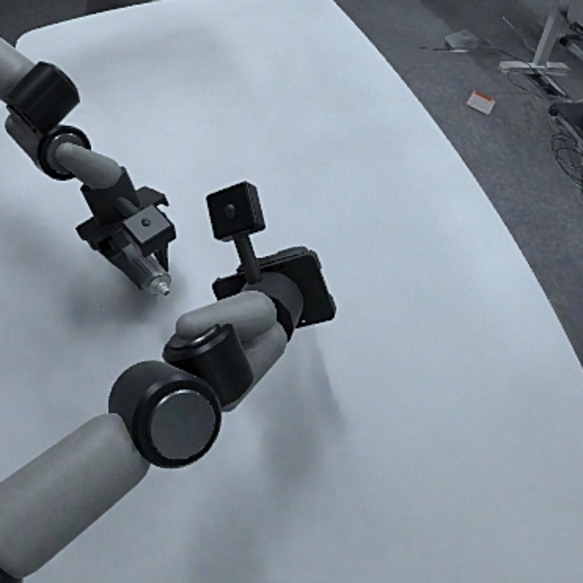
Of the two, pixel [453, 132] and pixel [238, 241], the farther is pixel [453, 132].
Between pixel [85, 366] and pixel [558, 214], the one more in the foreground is pixel [85, 366].
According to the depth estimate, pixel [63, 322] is 574 millimeters from the camera.
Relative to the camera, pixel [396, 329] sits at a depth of 594 millimeters.
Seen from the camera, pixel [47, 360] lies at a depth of 545 millimeters.
